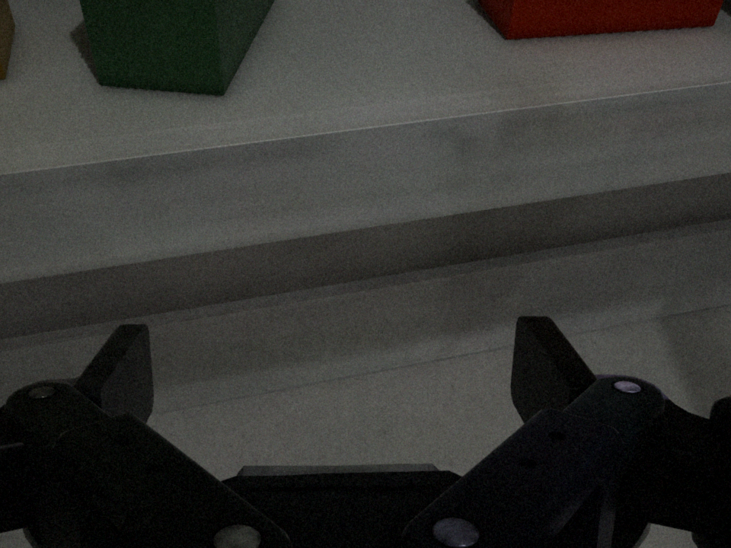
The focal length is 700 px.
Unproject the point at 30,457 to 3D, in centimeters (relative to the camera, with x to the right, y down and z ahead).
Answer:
(-5.3, 2.9, 10.9)

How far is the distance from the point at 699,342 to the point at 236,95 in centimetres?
83.4

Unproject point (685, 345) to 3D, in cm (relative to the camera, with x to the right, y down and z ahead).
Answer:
(42.4, 9.5, 95.8)

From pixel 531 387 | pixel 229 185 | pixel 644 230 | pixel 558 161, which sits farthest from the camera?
pixel 644 230

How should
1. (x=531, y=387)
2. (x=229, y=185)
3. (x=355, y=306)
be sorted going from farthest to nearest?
(x=355, y=306), (x=229, y=185), (x=531, y=387)

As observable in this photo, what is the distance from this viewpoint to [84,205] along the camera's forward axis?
28.9 centimetres

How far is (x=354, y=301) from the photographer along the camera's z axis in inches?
31.45

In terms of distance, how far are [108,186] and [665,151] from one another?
0.270 metres

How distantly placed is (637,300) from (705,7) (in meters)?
0.623

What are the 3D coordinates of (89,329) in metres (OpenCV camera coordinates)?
(-0.292, 0.059, 0.728)

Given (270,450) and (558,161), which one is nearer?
(558,161)

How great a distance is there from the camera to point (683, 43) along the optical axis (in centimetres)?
37.3

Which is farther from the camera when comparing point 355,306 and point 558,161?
point 355,306

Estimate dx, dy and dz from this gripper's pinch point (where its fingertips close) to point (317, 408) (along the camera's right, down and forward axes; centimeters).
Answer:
(-5.0, 14.6, 67.4)

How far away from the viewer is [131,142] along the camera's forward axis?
0.944ft

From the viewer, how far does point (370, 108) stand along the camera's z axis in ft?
1.031

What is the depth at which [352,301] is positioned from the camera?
0.799 m

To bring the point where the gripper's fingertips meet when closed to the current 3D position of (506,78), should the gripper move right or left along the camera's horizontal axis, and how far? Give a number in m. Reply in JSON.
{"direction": "right", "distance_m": 0.076}

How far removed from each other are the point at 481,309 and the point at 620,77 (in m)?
0.547

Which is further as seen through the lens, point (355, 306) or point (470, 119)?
point (355, 306)

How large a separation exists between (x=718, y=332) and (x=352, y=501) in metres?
1.004

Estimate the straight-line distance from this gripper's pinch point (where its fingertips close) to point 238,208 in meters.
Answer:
0.148

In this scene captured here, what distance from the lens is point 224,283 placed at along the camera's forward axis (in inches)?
29.49

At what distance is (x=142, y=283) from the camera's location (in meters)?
0.717

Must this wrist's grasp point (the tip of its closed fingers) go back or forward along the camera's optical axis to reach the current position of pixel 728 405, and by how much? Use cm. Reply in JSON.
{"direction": "back", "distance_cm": 6.0}

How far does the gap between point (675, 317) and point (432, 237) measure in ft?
1.379

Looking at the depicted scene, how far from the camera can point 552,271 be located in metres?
0.860
